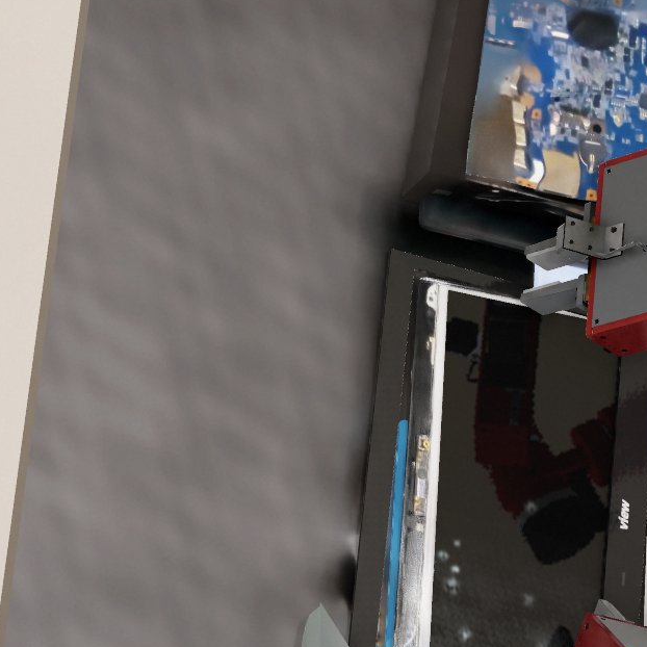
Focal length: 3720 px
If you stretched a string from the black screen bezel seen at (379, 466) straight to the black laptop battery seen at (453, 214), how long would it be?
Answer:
0.22 m
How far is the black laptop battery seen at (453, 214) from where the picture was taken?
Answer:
2.92 m
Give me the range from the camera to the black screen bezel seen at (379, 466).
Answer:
2.83 m
